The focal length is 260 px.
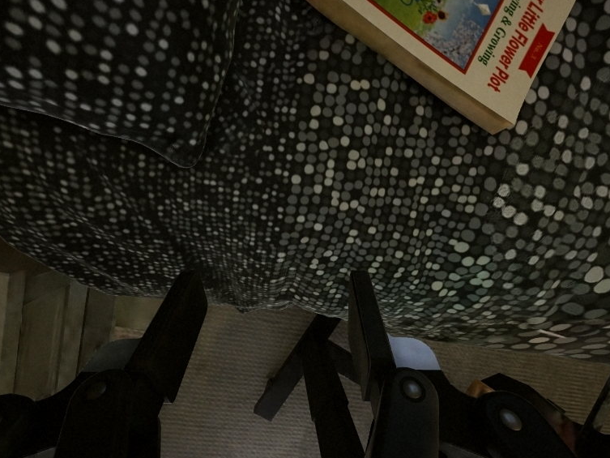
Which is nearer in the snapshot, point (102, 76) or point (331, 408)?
point (102, 76)

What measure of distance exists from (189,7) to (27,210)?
20.3 centimetres

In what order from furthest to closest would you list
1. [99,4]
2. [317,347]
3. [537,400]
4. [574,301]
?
[317,347]
[537,400]
[574,301]
[99,4]

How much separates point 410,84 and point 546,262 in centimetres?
24.2

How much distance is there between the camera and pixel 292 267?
0.288 metres

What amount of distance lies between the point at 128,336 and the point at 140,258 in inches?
35.00

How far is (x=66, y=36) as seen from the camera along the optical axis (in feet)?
0.380

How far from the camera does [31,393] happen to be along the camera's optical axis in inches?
12.98

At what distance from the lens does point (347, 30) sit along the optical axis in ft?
0.674

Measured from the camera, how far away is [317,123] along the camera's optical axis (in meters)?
0.214

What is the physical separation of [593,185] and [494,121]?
0.472ft

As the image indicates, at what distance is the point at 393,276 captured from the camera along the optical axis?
0.928ft

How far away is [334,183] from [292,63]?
0.102 m

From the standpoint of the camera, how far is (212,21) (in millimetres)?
148

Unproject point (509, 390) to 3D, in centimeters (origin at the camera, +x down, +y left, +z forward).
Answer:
(24.0, -30.3, 38.5)

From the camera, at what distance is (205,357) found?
977 millimetres

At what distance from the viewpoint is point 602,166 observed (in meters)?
0.256

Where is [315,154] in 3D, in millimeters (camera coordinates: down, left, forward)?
(-63, -9, 221)

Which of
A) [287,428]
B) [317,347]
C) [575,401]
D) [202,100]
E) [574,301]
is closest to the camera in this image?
[202,100]

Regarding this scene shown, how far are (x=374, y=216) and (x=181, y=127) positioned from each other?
17.4 cm

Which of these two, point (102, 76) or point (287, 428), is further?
point (287, 428)

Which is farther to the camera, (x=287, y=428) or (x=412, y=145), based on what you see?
(x=287, y=428)

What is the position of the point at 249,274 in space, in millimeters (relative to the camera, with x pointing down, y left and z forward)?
(51, 63, 293)
